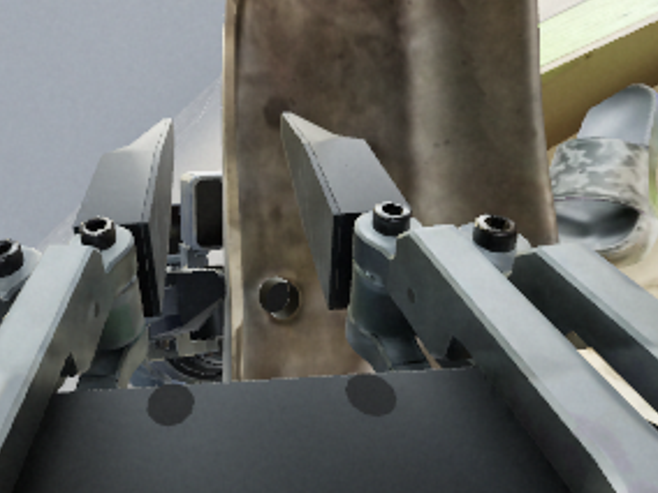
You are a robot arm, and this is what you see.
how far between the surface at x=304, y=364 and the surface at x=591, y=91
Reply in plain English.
Straight line: 730 mm.
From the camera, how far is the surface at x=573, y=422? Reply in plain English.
Close to 48 mm.
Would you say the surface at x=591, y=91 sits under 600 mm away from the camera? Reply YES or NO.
NO
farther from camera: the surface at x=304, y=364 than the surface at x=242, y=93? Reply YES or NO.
YES
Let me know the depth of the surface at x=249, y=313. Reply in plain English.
I'd say 168 mm.
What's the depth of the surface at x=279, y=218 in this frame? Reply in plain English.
Looks like 170 mm.
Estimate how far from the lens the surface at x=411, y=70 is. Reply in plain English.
About 188 mm from the camera.
